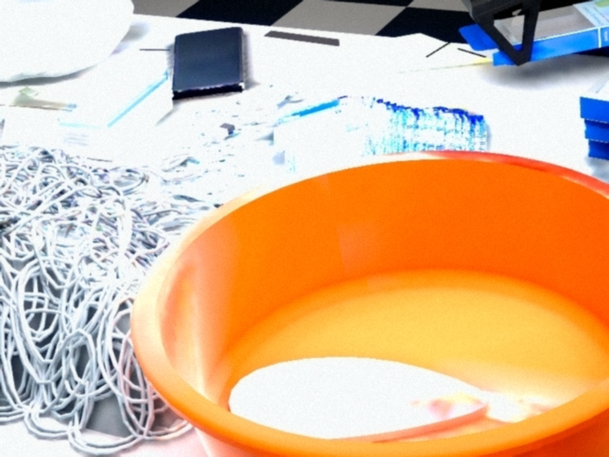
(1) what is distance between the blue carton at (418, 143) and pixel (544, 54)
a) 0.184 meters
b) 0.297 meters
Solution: a)
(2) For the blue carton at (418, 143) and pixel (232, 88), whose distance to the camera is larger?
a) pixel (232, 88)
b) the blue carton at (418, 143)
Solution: a)
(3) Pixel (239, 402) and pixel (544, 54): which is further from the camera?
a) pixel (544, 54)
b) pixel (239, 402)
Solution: a)
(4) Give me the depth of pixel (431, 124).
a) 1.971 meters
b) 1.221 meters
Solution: b)
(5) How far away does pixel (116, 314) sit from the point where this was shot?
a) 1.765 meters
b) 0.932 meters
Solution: b)
